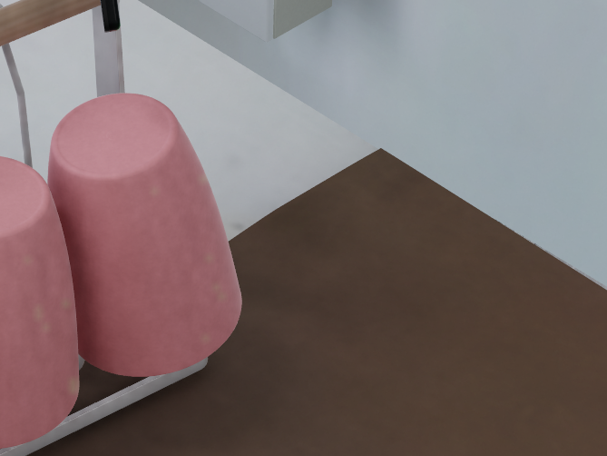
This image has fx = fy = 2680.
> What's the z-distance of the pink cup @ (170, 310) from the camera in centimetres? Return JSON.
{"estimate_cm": 112}
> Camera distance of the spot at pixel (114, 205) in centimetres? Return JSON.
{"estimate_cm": 109}
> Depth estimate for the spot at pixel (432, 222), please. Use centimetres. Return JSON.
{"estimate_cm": 131}
